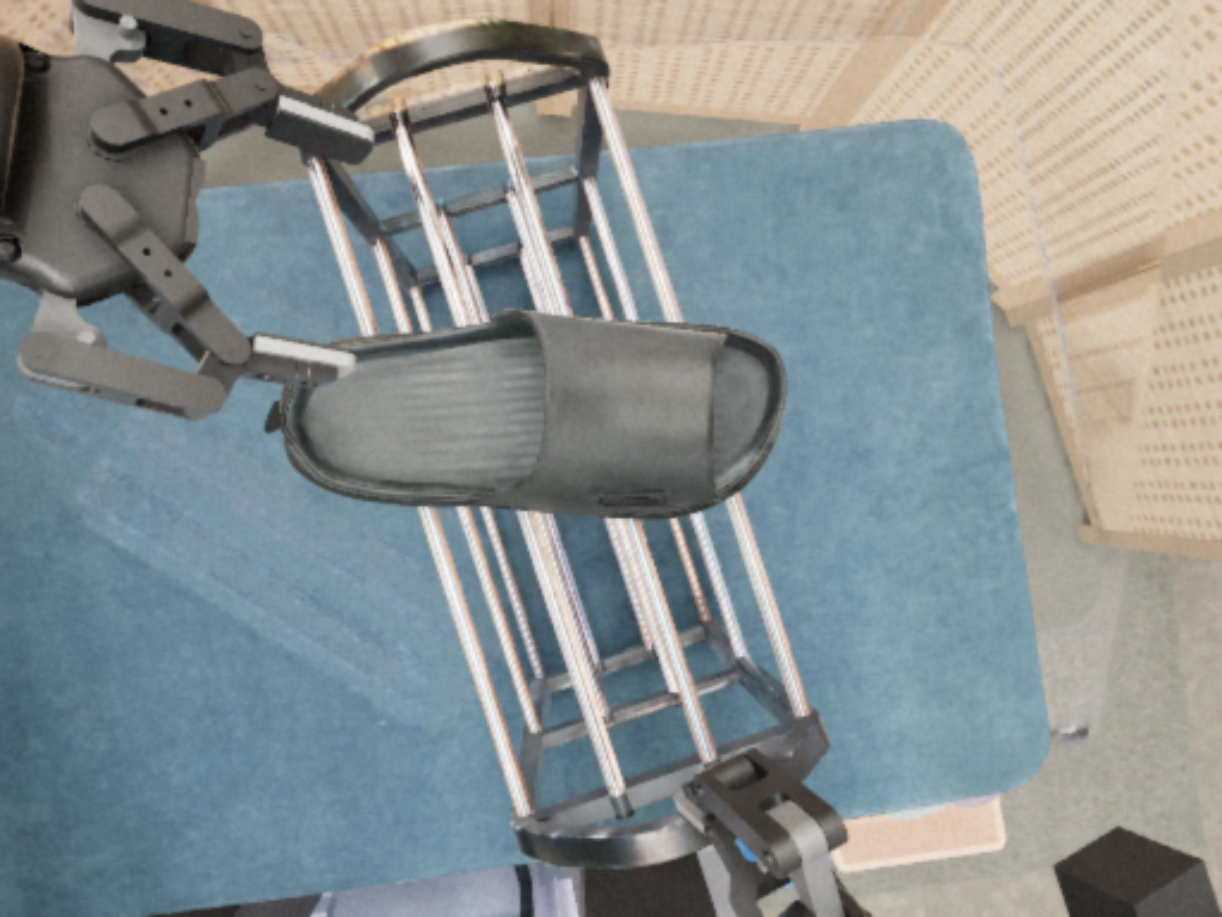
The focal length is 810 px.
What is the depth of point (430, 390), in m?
0.447
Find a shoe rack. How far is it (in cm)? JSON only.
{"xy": [569, 817], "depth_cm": 46.2}
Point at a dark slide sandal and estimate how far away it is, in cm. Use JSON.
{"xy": [557, 440], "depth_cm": 40.2}
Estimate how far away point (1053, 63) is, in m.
1.048
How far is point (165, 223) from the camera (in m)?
0.275
